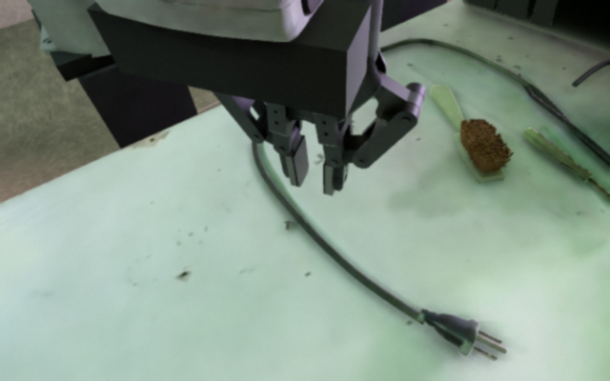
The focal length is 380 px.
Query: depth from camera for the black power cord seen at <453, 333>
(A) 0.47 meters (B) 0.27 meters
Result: (B)
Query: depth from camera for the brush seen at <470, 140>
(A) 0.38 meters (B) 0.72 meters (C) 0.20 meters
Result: (A)
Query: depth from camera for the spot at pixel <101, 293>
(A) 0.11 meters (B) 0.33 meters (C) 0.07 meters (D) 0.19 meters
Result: (B)
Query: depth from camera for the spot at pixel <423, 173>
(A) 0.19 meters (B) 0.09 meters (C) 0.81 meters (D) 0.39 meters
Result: (D)
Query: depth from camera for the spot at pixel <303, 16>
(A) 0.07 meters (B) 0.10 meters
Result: (B)
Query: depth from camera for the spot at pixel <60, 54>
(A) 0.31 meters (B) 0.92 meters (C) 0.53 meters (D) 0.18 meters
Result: (C)
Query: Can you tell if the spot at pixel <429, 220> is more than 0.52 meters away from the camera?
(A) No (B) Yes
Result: (A)
